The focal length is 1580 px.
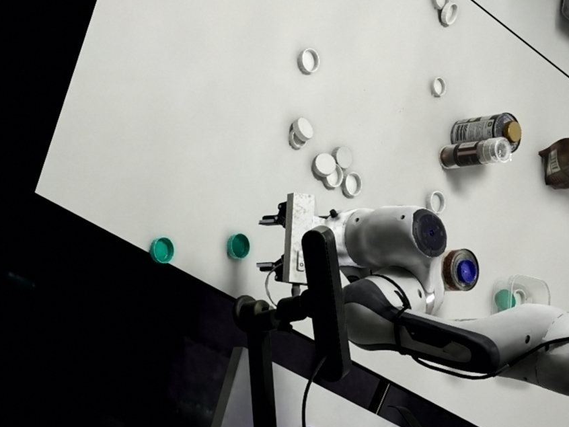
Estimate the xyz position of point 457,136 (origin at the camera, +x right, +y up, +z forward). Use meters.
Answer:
(0.317, 0.141, 2.923)

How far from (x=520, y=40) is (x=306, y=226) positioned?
0.967 meters

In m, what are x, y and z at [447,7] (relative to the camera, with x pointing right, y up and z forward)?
(0.299, 0.379, 2.920)

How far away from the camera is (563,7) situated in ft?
10.418

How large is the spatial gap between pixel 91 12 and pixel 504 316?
76.9cm

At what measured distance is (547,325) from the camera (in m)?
2.134

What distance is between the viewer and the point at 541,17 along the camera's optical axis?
3156 millimetres

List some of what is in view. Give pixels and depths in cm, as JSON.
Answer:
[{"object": "dark brown pouch", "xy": [566, 166], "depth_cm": 307.7}]

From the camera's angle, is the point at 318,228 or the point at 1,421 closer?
the point at 318,228

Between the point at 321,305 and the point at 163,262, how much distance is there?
70.2cm

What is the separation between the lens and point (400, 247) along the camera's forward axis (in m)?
2.249

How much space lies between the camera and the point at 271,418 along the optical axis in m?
1.820

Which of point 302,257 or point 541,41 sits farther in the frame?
point 541,41

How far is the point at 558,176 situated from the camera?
3.099 metres

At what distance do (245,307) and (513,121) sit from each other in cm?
116.9

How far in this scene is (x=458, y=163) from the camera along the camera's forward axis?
2.882m

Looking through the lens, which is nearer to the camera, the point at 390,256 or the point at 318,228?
the point at 318,228

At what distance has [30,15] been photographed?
269.5cm
